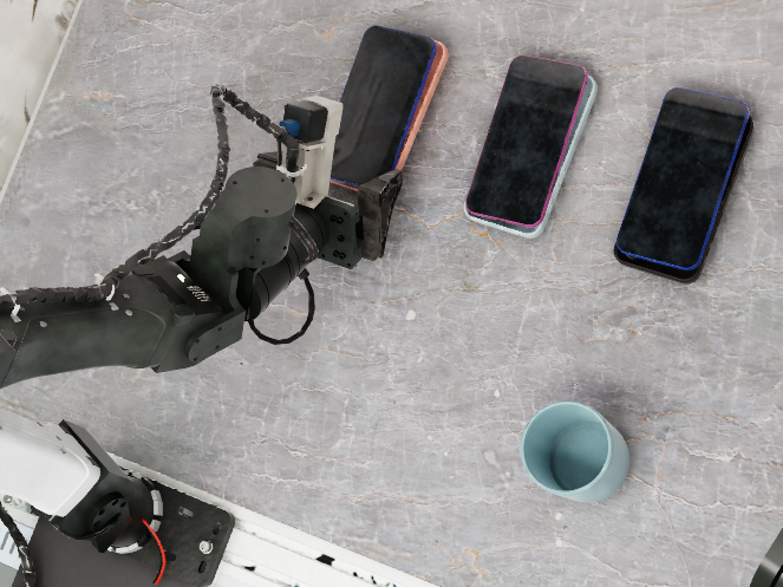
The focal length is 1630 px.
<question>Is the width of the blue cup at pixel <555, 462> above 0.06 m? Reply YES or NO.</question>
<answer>YES</answer>
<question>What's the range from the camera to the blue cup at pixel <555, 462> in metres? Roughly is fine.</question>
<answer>1.3 m</answer>
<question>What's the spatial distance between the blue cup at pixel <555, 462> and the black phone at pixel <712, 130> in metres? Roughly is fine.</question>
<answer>0.3 m</answer>
